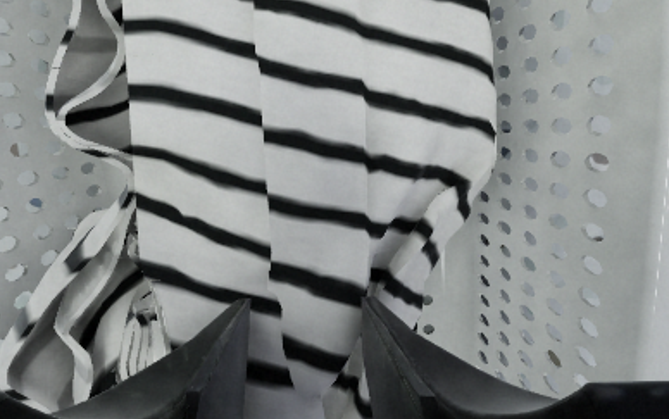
Q: Find out if the spot at pixel (388, 345) is farther than 20 centimetres from the camera
Reply YES or NO.
A: NO
Q: Work out how far the spot at pixel (209, 78) is from the spot at pixel (388, 345). Answer in centimeters. Roughly is fine.
A: The real-world distance between the spot at pixel (209, 78) and the spot at pixel (388, 345) is approximately 9 centimetres.
Q: What's the depth of the spot at pixel (0, 309) in this frame, in centimeters? Roughly is fine.
A: The z-distance from the camera to the spot at pixel (0, 309) is 17 centimetres.
Q: Find the real distance, not the image one, between the spot at pixel (90, 59) and the spot at pixel (637, 328). Answer in centimeters. Roughly is fine.
A: The spot at pixel (90, 59) and the spot at pixel (637, 328) are 20 centimetres apart.
Q: what depth is the spot at pixel (499, 137) at
Answer in centimeters. Roughly is fine.
A: The range from the camera to the spot at pixel (499, 137) is 20 centimetres.
Q: The spot at pixel (209, 78) or the spot at pixel (90, 59), farther from camera?
A: Seen from the camera, of the spot at pixel (209, 78) and the spot at pixel (90, 59) the further one is the spot at pixel (90, 59).
Q: Give the depth of the spot at pixel (387, 161) relative to the camera. Answer in centimeters. Roughly is fine.
A: Relative to the camera, the spot at pixel (387, 161) sits at a depth of 15 centimetres.
Q: What distance is the spot at pixel (637, 328) from the camera at, in centimeters? Roughly is fine.
A: The camera depth at the spot at pixel (637, 328) is 15 centimetres.
